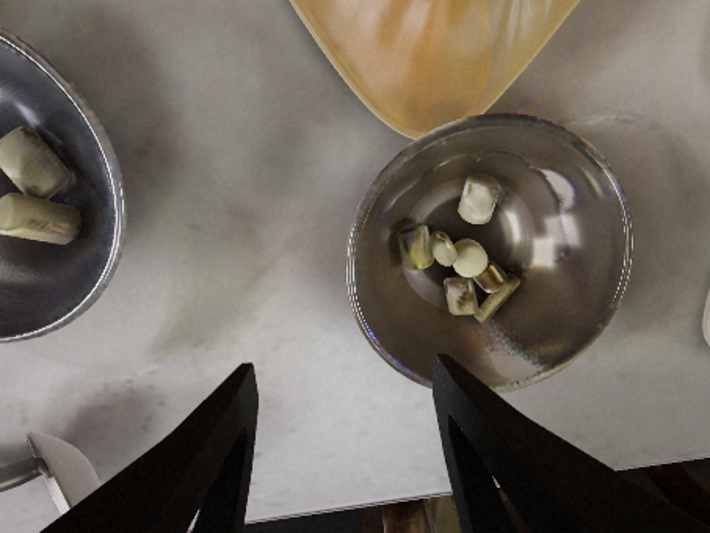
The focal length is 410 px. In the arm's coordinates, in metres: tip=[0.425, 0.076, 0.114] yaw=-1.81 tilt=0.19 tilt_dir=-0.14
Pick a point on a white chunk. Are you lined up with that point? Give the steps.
White chunk: pixel (478, 212)
Spot straight below the gripper: (343, 236)
Offset right in the picture ≈ 0.077 m
Offset up in the picture ≈ 0.017 m
Picture right, in the arm's axes = (cos(yaw), sin(yaw)) = (cos(-1.81), sin(-1.81)) = (-0.237, -0.972)
Picture up, in the arm's axes = (-sin(yaw), cos(yaw)) = (0.972, -0.237)
Move = offset right × picture right + offset up × picture up = 0.077 × (-0.237, -0.972) + 0.017 × (0.972, -0.237) = (-0.002, -0.079) m
New position = tip + move = (0.425, 0.076) + (-0.002, -0.079) = (0.423, -0.003) m
Length of the move = √((-0.002)² + (-0.079)²) = 0.079 m
Lined up (within 0.02 m)? 0.079 ≥ 0.02, so no
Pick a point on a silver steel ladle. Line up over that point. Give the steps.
Silver steel ladle: pixel (58, 464)
Spot straight below the gripper: (343, 236)
Offset right in the picture ≈ -0.159 m
Offset up in the picture ≈ -0.110 m
Picture right, in the arm's axes = (cos(yaw), sin(yaw)) = (cos(-1.81), sin(-1.81)) = (-0.237, -0.972)
Picture up, in the arm's axes = (-sin(yaw), cos(yaw)) = (0.972, -0.237)
Move = offset right × picture right + offset up × picture up = -0.159 × (-0.237, -0.972) + (-0.110) × (0.972, -0.237) = (-0.069, 0.181) m
New position = tip + move = (0.425, 0.076) + (-0.069, 0.181) = (0.356, 0.257) m
Length of the move = √((-0.069)² + 0.181²) = 0.194 m
Lined up before the move (within 0.02 m)? 0.194 ≥ 0.02, so no
